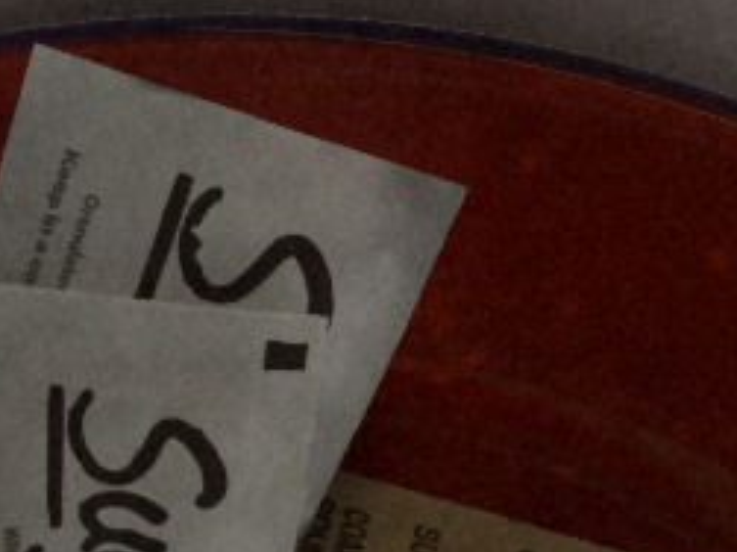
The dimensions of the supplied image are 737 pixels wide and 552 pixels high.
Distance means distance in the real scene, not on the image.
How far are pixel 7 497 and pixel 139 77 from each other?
1.84 inches

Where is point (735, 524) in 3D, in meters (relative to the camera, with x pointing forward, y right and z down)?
(0.227, 0.038, 0.026)

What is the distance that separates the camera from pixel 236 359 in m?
0.199

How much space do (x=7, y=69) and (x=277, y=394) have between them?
0.041 m

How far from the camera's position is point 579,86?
0.618 feet

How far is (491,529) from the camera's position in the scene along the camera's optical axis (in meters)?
0.228

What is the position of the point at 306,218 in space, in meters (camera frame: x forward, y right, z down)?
(0.194, -0.006, -0.005)

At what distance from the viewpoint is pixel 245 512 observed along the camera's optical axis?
0.693ft

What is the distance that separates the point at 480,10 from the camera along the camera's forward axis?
208mm

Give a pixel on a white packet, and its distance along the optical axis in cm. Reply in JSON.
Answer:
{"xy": [195, 459], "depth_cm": 20.5}

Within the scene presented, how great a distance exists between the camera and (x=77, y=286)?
0.646 feet

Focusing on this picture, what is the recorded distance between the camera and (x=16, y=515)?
208 millimetres

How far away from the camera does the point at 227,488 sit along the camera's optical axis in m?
0.208
